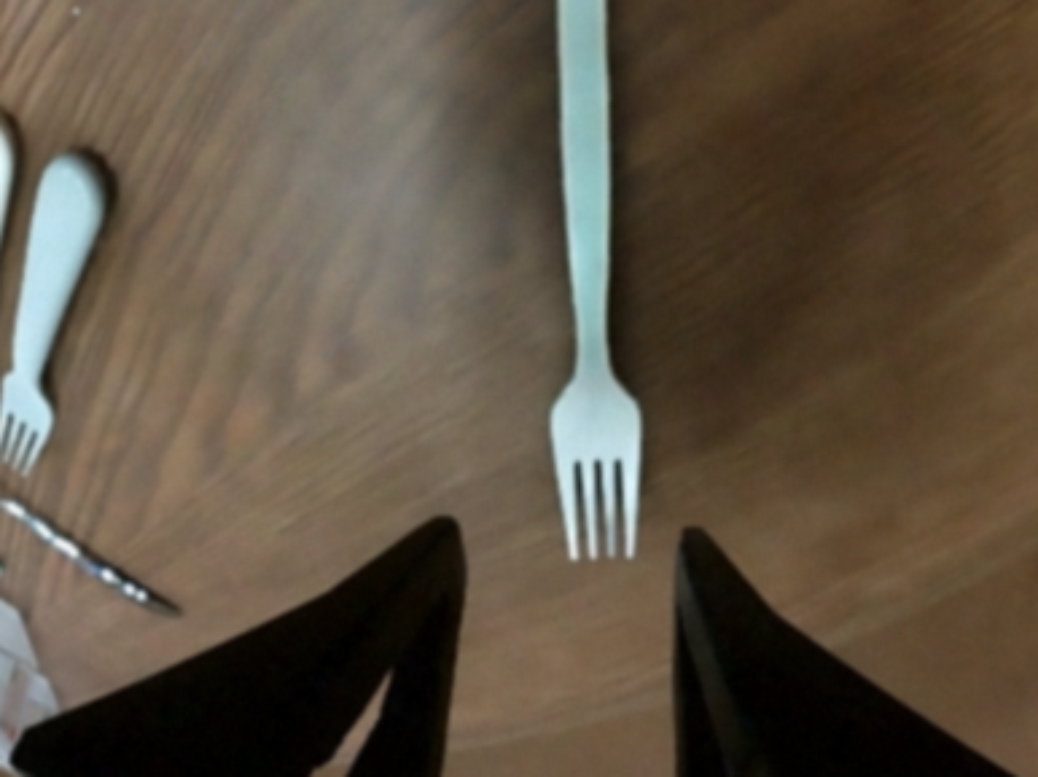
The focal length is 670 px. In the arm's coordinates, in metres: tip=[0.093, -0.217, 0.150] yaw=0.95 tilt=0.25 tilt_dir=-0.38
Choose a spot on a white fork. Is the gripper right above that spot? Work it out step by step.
White fork: pixel (590, 420)
Going straight down, the gripper lands at: (566, 302)
Error right in the picture ≈ 0.005 m
Error up in the picture ≈ -0.042 m
Picture right, in the arm's axes = (cos(yaw), sin(yaw)) = (cos(0.95), sin(0.95)) = (0.582, 0.813)
Picture up, in the arm's axes = (-sin(yaw), cos(yaw)) = (-0.813, 0.582)
Move = error right * picture right + error up * picture up = 0.005 * (0.582, 0.813) + (-0.042) * (-0.813, 0.582) = (0.037, -0.020) m
Target = tip + move = (0.093, -0.217) + (0.037, -0.020) = (0.130, -0.237) m
Distance to move = sqrt(0.037^2 + (-0.020)^2) = 0.042 m
Lined up (within 0.02 m)? 0.042 >= 0.02, so no
